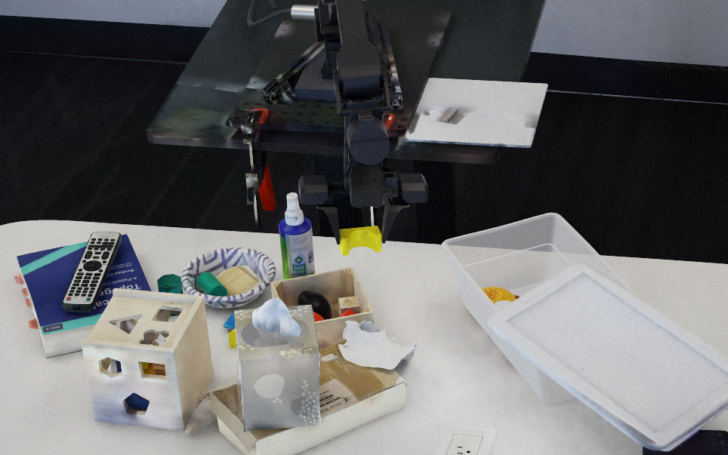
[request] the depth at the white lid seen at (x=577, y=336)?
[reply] 2.68 metres.
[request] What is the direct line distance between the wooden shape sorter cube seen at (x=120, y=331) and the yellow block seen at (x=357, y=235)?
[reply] 0.38 metres.
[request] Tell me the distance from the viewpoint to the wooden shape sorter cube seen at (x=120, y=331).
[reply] 2.74 metres.
